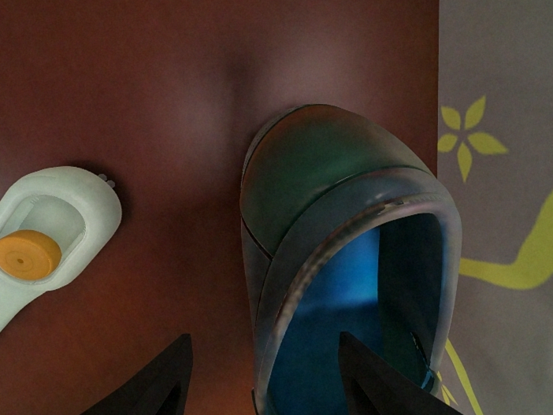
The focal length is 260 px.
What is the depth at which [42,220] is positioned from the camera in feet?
0.40

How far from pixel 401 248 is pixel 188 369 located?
0.339ft

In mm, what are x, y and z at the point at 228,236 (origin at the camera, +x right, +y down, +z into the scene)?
(-31, 19, 166)

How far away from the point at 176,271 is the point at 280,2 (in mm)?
163

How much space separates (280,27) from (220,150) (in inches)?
2.69

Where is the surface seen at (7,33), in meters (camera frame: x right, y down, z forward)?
(-0.126, -0.082, 0.119)

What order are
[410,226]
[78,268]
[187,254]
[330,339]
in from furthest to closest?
1. [330,339]
2. [187,254]
3. [78,268]
4. [410,226]

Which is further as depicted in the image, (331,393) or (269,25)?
(331,393)

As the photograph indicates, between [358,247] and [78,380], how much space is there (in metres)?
0.23

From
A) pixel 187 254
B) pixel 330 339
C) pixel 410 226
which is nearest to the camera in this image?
pixel 410 226

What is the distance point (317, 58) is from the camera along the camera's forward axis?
0.14 m

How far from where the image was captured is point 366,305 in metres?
0.17

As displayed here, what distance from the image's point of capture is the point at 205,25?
0.421 feet

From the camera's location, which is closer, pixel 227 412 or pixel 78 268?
pixel 78 268

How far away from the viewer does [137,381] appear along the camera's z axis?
63 mm

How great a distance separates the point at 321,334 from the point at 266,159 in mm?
149

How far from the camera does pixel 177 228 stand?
0.525 feet

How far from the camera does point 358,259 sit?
0.484 feet

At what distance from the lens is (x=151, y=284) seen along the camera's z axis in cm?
17.1

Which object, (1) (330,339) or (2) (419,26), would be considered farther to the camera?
(1) (330,339)

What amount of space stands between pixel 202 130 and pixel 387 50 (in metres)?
0.11

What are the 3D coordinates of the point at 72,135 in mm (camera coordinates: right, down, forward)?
(-110, -38, 136)

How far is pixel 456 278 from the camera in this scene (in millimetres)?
76
